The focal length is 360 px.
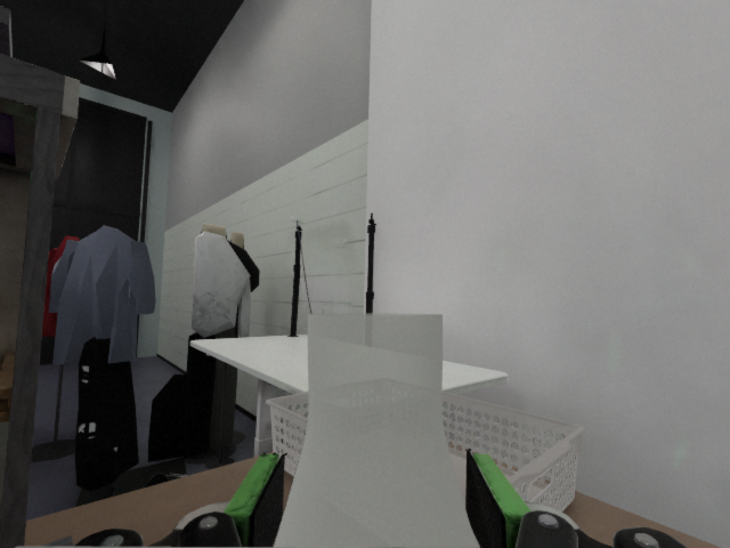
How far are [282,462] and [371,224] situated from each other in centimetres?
146.3

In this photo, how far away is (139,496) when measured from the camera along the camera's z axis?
35.7 cm

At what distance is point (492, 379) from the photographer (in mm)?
902

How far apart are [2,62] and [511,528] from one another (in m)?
0.253

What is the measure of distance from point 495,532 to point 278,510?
0.069 m

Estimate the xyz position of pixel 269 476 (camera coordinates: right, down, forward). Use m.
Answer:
(-0.030, 0.064, 0.114)

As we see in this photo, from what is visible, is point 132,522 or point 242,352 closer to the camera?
point 132,522

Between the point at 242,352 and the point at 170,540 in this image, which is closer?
the point at 170,540

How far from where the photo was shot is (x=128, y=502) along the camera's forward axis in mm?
345

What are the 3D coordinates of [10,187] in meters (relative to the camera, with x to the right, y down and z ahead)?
(-0.240, -0.058, 0.244)

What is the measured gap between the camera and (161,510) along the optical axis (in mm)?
333

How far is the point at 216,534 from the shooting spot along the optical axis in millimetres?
81

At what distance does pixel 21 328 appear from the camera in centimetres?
15.4

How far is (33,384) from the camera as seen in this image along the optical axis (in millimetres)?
156

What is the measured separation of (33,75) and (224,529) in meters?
0.201

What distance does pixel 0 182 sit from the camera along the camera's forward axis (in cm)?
24.0

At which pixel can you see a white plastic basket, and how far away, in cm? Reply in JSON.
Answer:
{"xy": [535, 491], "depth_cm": 37.9}

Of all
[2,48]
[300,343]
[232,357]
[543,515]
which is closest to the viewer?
[543,515]
